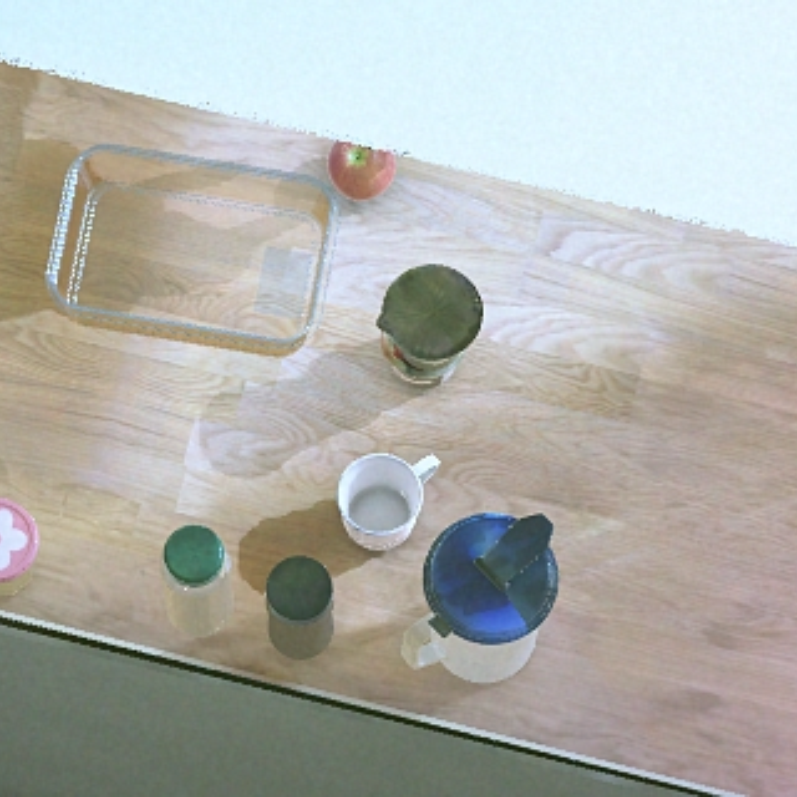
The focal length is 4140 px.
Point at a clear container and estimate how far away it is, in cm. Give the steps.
Pixel: (185, 287)
Endpoints: (55, 227), (330, 273)
Size in pixels = √((330 − 55)² + (273 − 227)²) = 279 px
Actual size ≈ 28.2 cm
Distance = focal length × actual size / size in pixels = 4140 × 28.2 / 279 = 418.5 cm
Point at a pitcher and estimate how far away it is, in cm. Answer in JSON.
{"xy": [454, 656], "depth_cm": 402.5}
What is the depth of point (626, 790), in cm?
407.7
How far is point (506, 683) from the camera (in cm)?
409.3
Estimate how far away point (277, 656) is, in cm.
410.7
